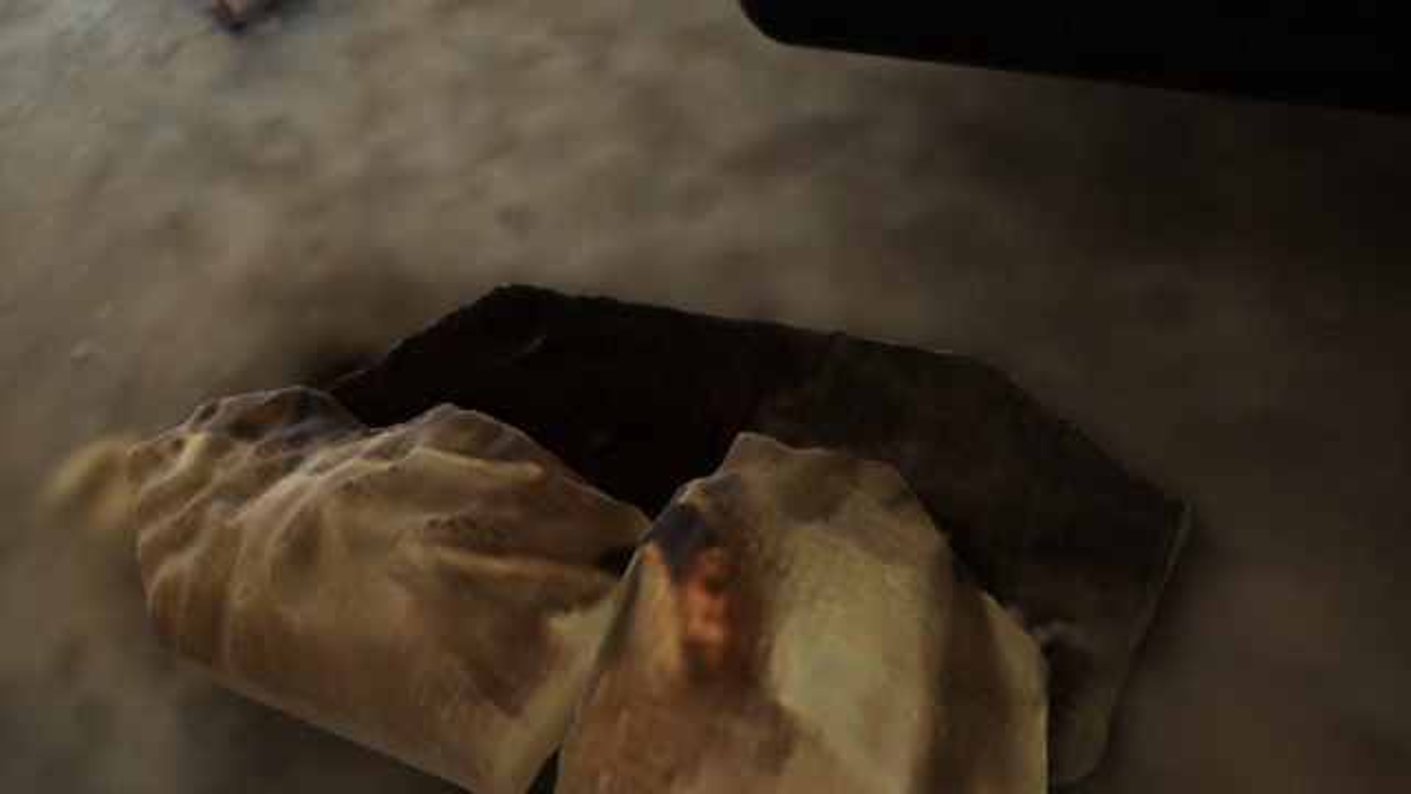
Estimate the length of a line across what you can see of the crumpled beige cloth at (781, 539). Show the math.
Physical size ≈ 31.0 cm
Edge pixels: (139, 539), (1185, 539)
Size in the image = 1185 − 139 = 1046 px
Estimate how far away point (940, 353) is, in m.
0.28
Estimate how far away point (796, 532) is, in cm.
19.4
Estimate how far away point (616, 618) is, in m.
0.20
